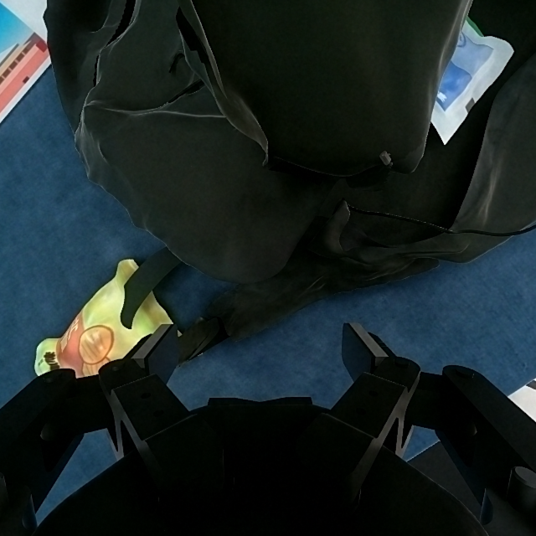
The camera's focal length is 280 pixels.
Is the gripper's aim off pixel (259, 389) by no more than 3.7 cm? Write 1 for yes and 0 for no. 0
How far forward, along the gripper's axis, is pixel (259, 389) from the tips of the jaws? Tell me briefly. Looks like 5.9 cm.
